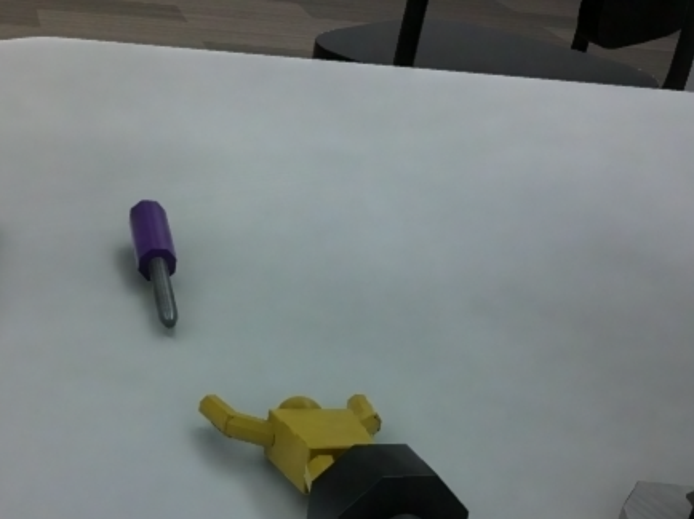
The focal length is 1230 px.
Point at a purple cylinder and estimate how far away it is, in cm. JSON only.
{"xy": [143, 227], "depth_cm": 33.1}
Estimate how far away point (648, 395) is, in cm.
30.4
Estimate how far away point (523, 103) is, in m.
0.55
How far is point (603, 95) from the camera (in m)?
0.58
